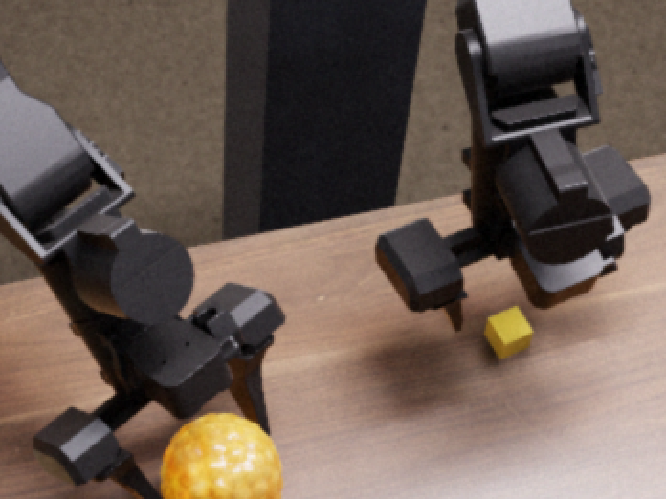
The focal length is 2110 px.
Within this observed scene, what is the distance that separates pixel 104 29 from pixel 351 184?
79.5 centimetres

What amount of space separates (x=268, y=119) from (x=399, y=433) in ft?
1.547

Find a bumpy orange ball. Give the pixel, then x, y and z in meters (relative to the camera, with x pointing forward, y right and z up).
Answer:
(217, 498), at (1.397, -0.077, -0.165)

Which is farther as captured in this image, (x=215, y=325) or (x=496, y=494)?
(x=496, y=494)

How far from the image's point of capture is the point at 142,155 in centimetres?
265.4

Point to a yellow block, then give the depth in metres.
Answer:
(515, 335), 1.543 metres

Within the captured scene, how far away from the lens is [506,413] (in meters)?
1.539

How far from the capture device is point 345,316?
157.1 cm

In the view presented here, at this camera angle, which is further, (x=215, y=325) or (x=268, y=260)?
(x=268, y=260)

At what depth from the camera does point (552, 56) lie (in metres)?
1.313

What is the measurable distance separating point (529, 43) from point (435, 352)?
1.075 feet

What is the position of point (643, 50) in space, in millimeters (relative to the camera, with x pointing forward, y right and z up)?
(2775, 404, 259)

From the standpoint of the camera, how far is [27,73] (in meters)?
2.707

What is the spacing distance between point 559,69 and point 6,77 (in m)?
0.346

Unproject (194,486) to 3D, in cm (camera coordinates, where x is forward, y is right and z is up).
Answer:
(140.0, -9.2, -15.8)

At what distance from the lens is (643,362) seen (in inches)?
61.66

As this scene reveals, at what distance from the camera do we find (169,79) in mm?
2714

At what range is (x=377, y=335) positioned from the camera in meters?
1.565
